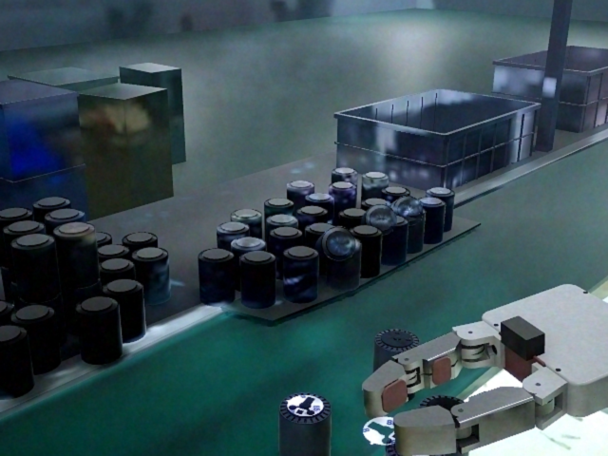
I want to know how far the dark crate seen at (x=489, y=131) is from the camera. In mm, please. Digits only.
1890
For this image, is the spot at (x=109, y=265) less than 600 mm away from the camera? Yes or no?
no
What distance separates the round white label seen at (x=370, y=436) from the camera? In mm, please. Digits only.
689
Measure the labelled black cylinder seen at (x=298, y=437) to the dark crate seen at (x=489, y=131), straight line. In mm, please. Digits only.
1271
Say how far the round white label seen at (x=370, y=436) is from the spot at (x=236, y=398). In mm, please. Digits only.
346
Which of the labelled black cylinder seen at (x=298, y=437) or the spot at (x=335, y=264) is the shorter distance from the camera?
labelled black cylinder seen at (x=298, y=437)
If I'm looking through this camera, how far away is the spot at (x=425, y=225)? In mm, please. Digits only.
1470
